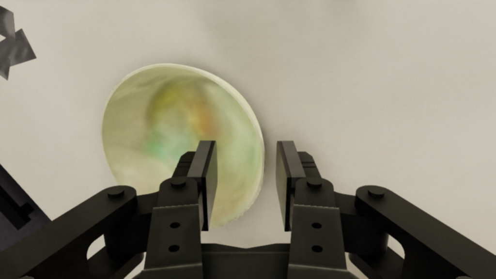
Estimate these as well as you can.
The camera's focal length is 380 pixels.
Input: Range to the spot at pixel (451,99)? Give it in millimeters. Return JSON.
Output: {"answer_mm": 169}
Input: How far laterally do the gripper fingers have to travel to be aligned with the spot at pixel (464,26)? Give it in millimeters. Return JSON. Positive means right.
Output: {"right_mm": 91}
Input: The spot at pixel (298,13), relative to the gripper: left side or right side? Return JSON.
Output: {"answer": "right"}
Input: State the up/down offset of the spot at pixel (451,99) from the gripper's pointing line in the tool frame. Give it in millimeters. Return JSON. Count down as positive.
Output: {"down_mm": -25}
